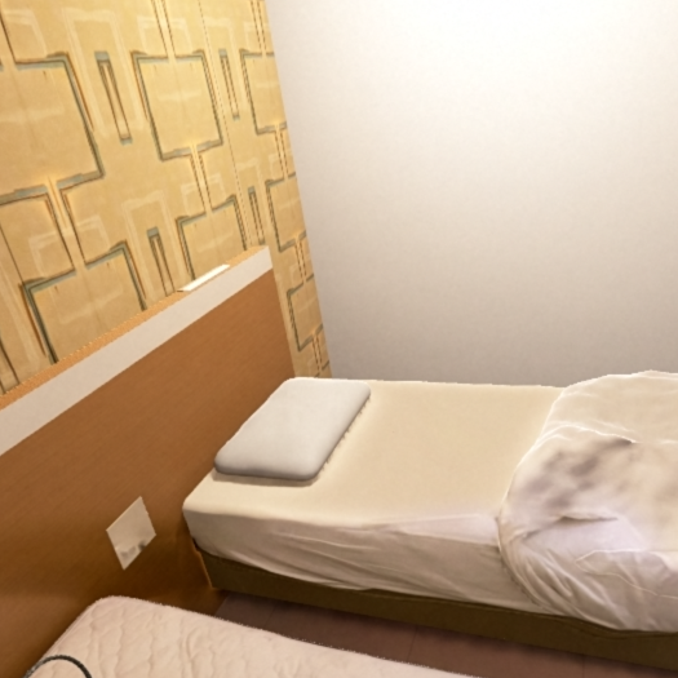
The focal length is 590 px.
The segment joining the white duvet at (605, 459) and the pillow at (271, 439) has a length of 1.2 m.
In this image, the depth of pixel (20, 566) is roughly 1.6 m.
The white duvet at (605, 459) is at a depth of 1.7 m.
Along the camera's viewing axis, the pillow at (271, 439) is 2.2 m out.
